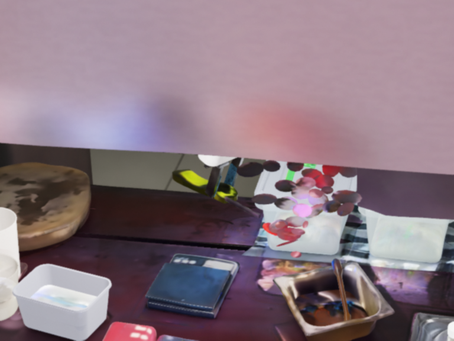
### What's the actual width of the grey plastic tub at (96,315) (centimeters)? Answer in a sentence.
Edge to edge, the grey plastic tub at (96,315) spans 17 centimetres.

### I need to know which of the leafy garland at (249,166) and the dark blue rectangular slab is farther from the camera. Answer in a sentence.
Of the leafy garland at (249,166) and the dark blue rectangular slab, the more remote from the camera is the dark blue rectangular slab.

